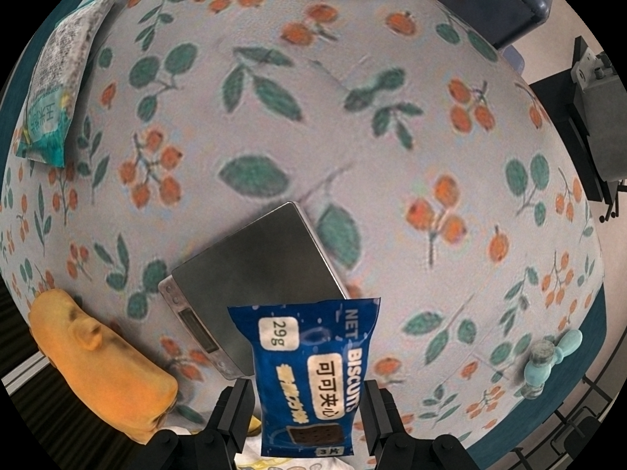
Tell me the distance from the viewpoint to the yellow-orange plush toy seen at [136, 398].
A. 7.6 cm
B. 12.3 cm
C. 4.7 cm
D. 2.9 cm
B.

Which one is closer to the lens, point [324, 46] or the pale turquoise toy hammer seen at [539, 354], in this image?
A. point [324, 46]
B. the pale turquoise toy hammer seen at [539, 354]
A.

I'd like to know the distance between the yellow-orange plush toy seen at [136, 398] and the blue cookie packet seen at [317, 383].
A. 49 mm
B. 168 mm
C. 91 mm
B.

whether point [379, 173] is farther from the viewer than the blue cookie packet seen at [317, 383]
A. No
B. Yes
B.

